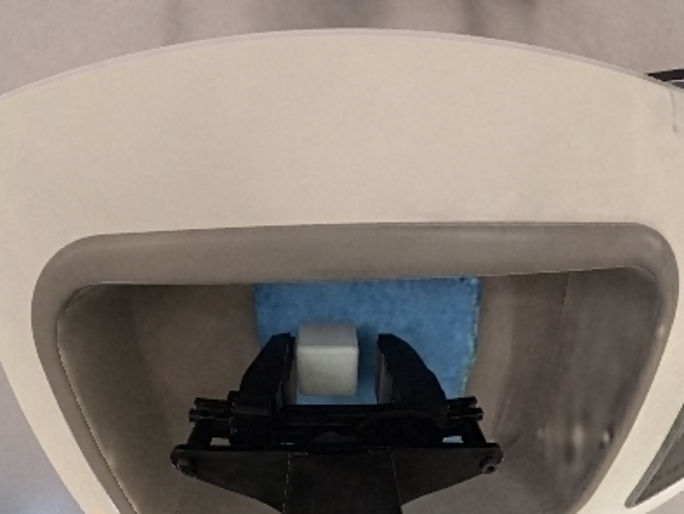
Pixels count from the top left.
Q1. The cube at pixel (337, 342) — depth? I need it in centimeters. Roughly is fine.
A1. 14

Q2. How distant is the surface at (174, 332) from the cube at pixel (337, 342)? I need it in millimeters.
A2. 88

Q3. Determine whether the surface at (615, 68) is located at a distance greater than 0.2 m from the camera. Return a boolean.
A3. false

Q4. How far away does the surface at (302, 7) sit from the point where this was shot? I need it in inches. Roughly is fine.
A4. 20

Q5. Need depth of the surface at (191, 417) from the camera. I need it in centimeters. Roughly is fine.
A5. 11

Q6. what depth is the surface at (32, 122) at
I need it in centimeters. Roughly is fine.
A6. 8

